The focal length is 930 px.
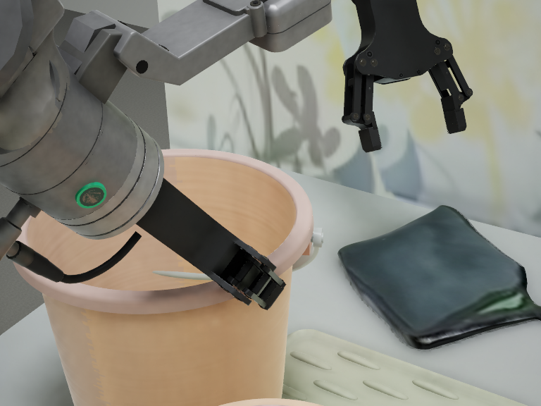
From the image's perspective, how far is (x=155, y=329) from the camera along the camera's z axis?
1.772ft

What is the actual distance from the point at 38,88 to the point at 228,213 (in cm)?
33.4

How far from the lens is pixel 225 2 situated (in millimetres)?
428

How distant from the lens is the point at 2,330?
196.0 cm

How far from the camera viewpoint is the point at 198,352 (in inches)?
21.86

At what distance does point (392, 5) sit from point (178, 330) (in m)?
0.34

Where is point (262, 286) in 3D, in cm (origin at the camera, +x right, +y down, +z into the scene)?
(-0.4, 4.4, 48.8)

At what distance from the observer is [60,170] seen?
1.240 ft

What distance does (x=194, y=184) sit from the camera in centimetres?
68.3

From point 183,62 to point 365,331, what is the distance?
43.3 cm

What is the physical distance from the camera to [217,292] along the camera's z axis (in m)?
0.52

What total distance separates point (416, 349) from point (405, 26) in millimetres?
264

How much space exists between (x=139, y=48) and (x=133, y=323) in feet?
0.67

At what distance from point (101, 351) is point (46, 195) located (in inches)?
7.66

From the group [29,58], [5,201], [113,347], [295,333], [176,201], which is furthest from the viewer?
[5,201]

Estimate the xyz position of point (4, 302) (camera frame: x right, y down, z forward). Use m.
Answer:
(-0.586, 0.220, 2.042)

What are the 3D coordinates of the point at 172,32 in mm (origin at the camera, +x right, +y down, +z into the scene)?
(-44, -77, 422)

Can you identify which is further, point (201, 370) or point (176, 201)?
point (201, 370)

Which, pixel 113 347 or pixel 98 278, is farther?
pixel 98 278

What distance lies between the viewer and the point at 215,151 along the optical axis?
2.213ft

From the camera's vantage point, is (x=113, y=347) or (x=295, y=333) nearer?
(x=113, y=347)

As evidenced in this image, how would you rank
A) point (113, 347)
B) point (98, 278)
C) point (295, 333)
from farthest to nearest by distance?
point (295, 333) → point (98, 278) → point (113, 347)

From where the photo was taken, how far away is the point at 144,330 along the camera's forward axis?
541mm
